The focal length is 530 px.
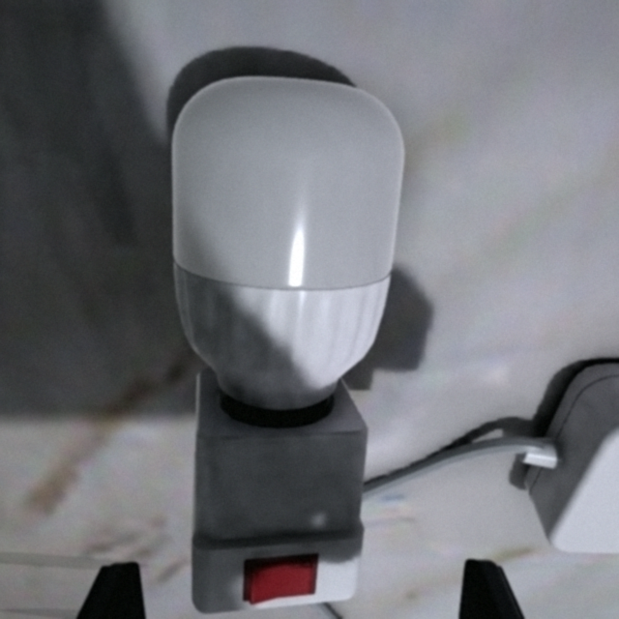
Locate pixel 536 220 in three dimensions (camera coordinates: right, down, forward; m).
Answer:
(0.065, -0.026, 0.153)

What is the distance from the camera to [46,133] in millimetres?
138

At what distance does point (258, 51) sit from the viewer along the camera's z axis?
127 millimetres

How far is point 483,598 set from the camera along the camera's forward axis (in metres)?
0.105

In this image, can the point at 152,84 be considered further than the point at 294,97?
Yes

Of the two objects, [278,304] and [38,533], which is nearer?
[278,304]

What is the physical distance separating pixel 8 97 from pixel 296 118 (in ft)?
0.280

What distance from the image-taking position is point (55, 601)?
0.280 m

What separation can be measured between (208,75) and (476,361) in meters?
0.124

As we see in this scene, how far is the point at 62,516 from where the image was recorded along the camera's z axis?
23.6 centimetres

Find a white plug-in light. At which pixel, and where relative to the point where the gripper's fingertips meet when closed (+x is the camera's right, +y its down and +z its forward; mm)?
(271, 521), offset (-7, -12, -5)

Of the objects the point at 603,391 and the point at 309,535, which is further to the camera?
the point at 603,391

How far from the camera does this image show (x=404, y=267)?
16.2 centimetres

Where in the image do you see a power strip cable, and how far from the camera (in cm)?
(537, 444), 19.0 cm

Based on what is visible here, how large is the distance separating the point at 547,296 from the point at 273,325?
4.17 inches

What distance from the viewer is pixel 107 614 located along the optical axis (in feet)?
0.335

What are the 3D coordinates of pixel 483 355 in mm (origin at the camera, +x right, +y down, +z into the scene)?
(60, 16, 183)

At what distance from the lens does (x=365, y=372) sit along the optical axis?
0.615ft

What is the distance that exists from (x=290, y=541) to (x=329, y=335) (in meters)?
0.053
